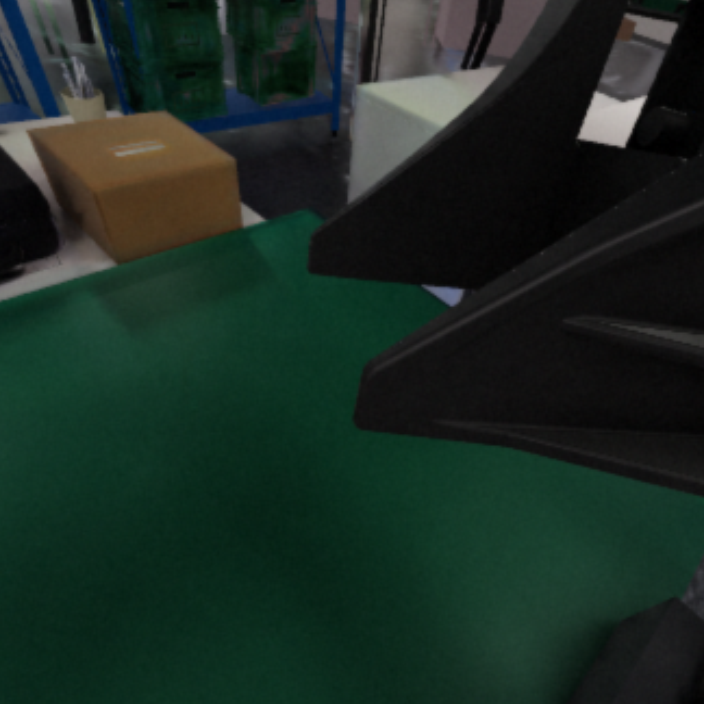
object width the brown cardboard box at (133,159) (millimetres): 286
